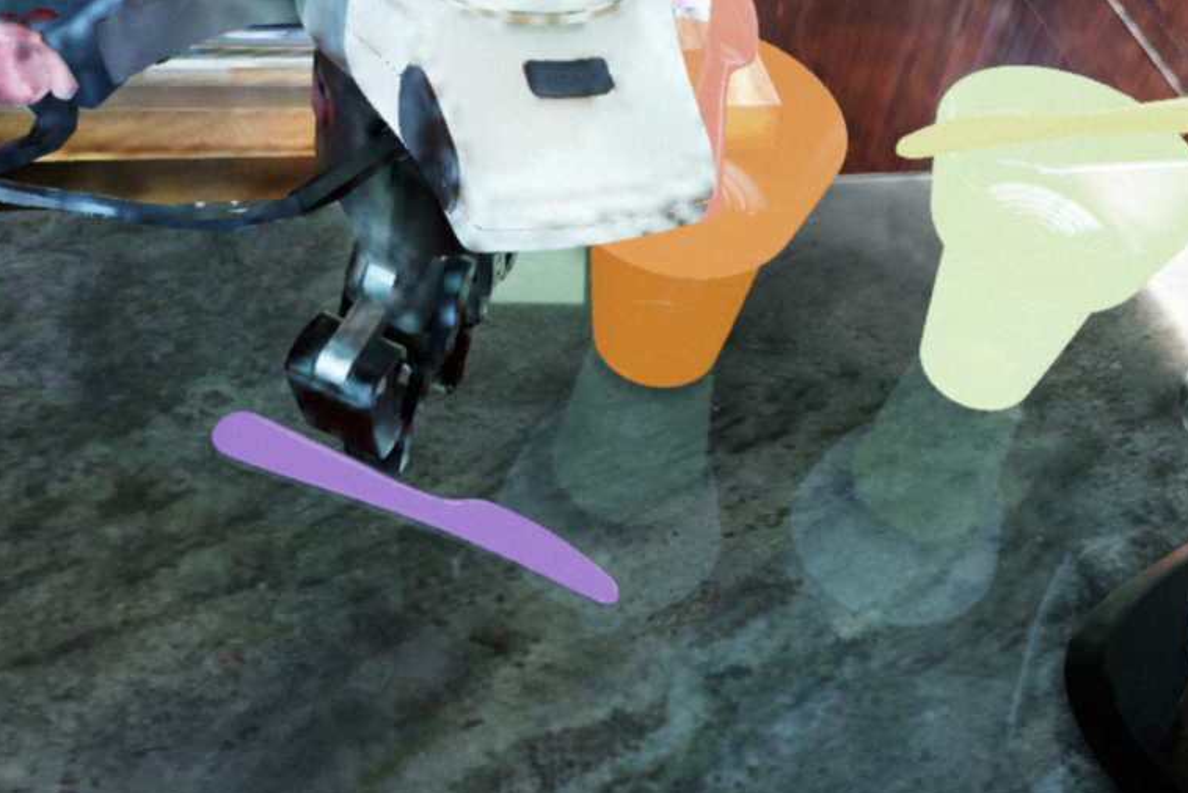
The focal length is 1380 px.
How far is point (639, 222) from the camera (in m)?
0.33
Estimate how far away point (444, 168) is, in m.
0.32
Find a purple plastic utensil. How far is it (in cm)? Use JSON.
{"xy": [545, 559], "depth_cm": 54.6}
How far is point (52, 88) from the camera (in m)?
0.33
